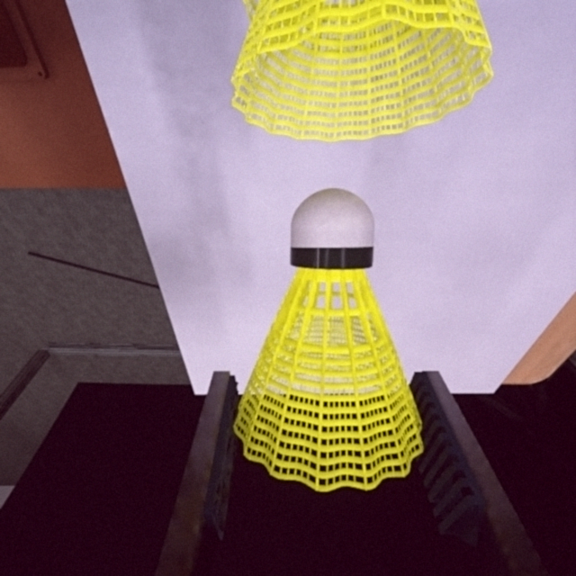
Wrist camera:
the point at 252,454 / the yellow shuttlecock @ 335,219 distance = 140 cm
the yellow shuttlecock @ 335,219 camera distance = 8 cm
3D distance between the point at 41,345 and the point at 265,137 = 160 cm
camera depth of the point at 118,261 = 105 cm
